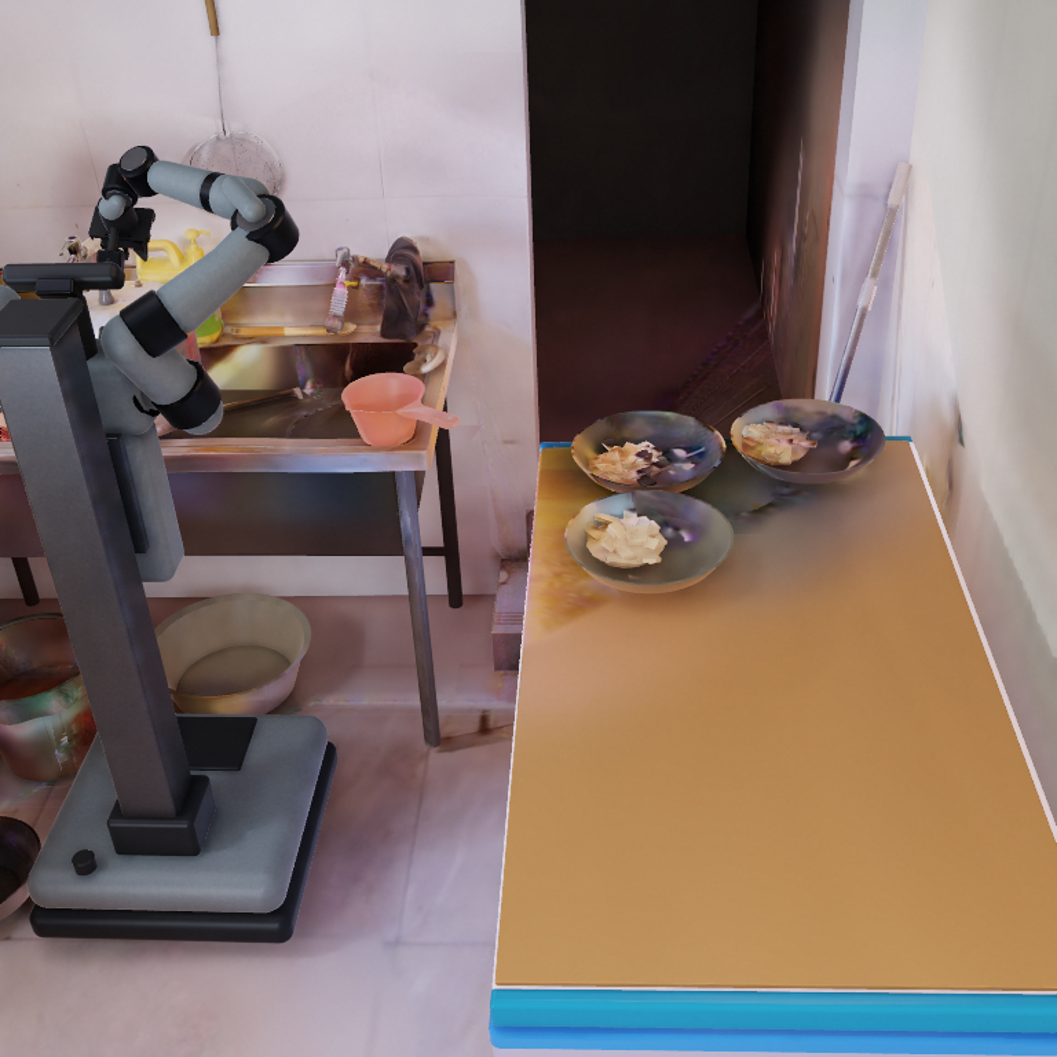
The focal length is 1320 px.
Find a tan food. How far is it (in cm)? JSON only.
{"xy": [767, 446], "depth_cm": 217.7}
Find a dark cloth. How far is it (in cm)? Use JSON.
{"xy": [405, 291], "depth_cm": 278.1}
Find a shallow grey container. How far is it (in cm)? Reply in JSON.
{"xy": [703, 536], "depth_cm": 200.4}
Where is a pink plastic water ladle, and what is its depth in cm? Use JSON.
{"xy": [388, 408], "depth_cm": 249.9}
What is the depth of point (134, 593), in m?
2.138
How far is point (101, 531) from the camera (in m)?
2.007
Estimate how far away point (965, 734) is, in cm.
164.7
